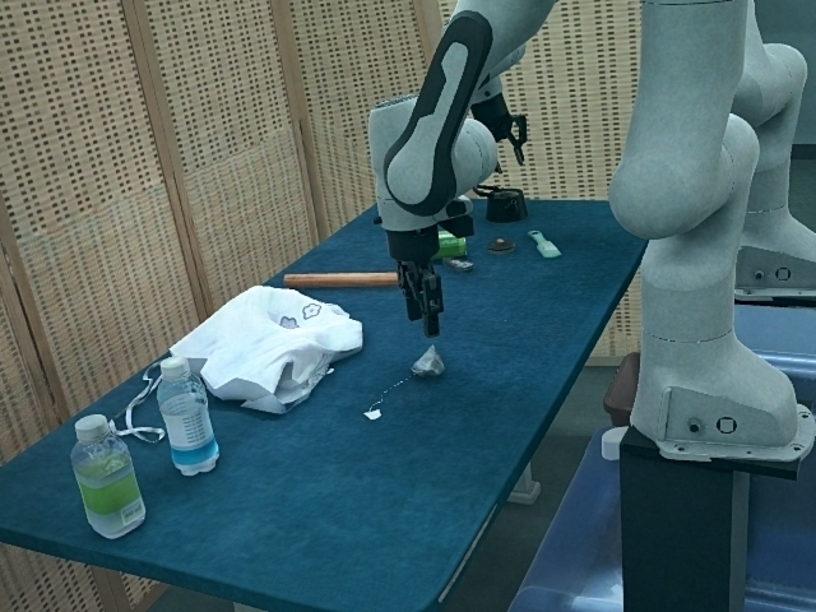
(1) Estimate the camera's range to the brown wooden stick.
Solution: 1.75 m
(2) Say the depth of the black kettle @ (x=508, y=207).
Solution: 2.02 m
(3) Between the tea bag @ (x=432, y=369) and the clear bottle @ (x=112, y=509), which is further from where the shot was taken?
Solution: The tea bag
